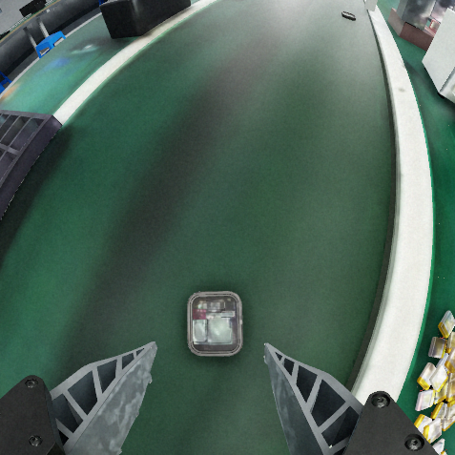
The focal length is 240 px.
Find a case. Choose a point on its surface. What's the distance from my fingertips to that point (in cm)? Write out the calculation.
Where the fingertips would meet: pixel (210, 357), depth: about 10.4 cm
Case: pixel (221, 338), depth: about 13.9 cm
Forward = object depth - fingertip depth = 13.9 - 10.4 = 3.5 cm
Right of the fingertips: about 0.5 cm
Down from the fingertips: about 0.7 cm
Distance = sqrt(forward^2 + right^2 + down^2) = sqrt(3.5^2 + 0.5^2 + 0.7^2) = 3.6 cm
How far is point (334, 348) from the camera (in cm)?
13.7
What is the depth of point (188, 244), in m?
0.17
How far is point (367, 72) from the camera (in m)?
0.25
